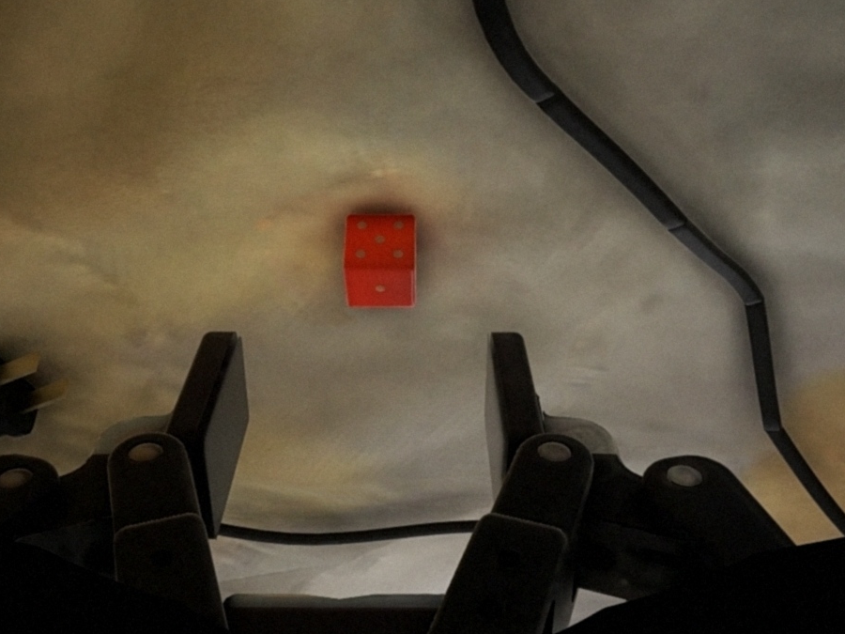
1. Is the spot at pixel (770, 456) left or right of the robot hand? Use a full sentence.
From the hand's current position, the spot at pixel (770, 456) is to the right.
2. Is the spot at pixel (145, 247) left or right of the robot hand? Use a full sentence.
From the hand's current position, the spot at pixel (145, 247) is to the left.
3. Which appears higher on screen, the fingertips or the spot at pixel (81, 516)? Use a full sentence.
In the image, the fingertips appear higher than the spot at pixel (81, 516).
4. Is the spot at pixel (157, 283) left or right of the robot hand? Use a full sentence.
From the hand's current position, the spot at pixel (157, 283) is to the left.
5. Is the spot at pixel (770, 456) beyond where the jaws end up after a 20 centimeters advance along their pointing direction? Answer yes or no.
no
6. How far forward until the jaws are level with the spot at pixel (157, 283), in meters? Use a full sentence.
Along the gripper's pointing direction, the spot at pixel (157, 283) lies ahead of the fingertips by 0.050 meters.
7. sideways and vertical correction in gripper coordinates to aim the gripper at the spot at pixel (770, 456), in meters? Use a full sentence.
The in-plane displacement from the gripper axis to the spot at pixel (770, 456) amounts to 0.122 meters right and 0.081 meters down.
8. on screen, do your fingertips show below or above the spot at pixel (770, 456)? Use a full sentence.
In the image, the fingertips are above the spot at pixel (770, 456).
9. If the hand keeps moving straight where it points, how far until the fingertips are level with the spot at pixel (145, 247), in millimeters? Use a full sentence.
Moving straight along its axis, the tool tip reaches the level of the spot at pixel (145, 247) after 41 millimeters.
